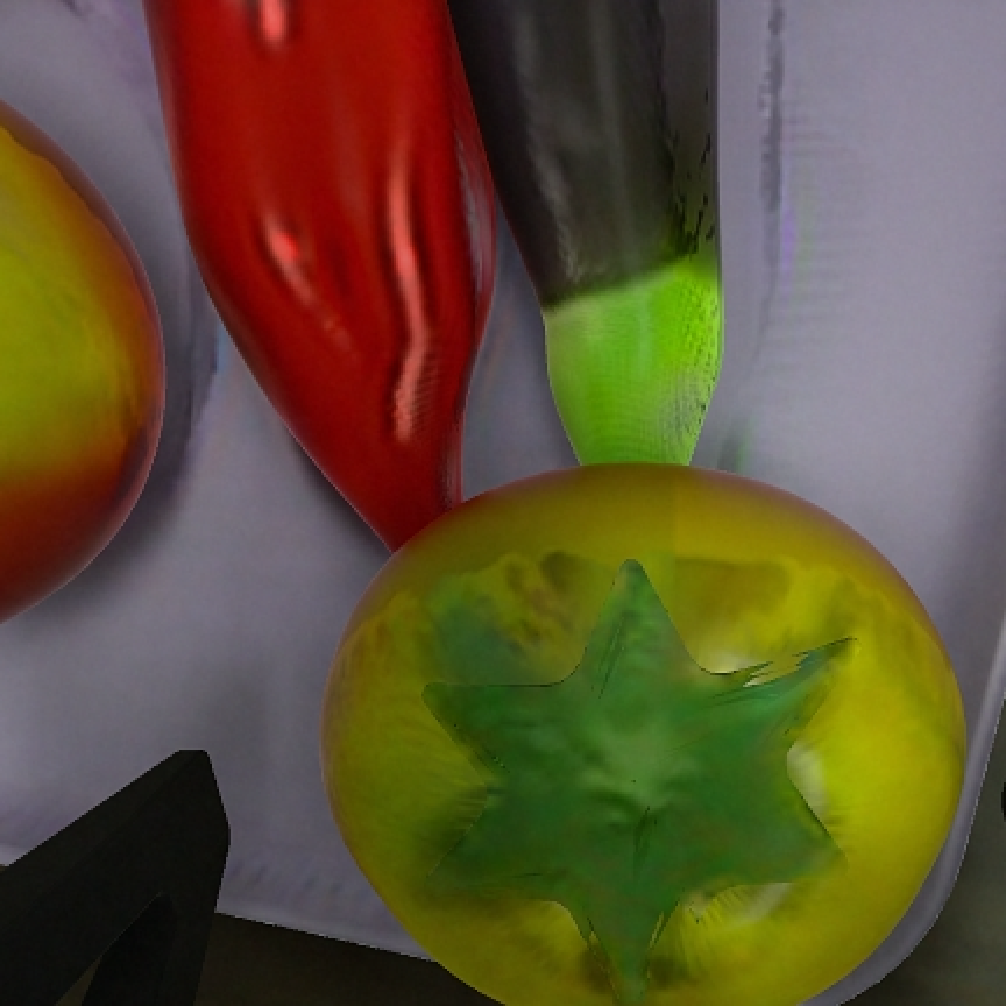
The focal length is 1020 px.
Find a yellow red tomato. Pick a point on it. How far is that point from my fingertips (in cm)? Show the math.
Where the fingertips would meet: pixel (616, 775), depth ≈ 11.4 cm
Yellow red tomato: pixel (634, 704), depth ≈ 9.6 cm
Ahead = object depth - fingertip depth = 9.6 - 11.4 = -1.8 cm
Right of the fingertips ≈ 0.2 cm
Down from the fingertips ≈ -1.1 cm
Straight-line distance = sqrt(ahead^2 + right^2 + down^2) = sqrt((-1.8)^2 + 0.2^2 + (-1.1)^2) = 2.1 cm
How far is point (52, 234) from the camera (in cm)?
11.0
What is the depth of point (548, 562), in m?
0.102
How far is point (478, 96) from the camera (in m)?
0.126
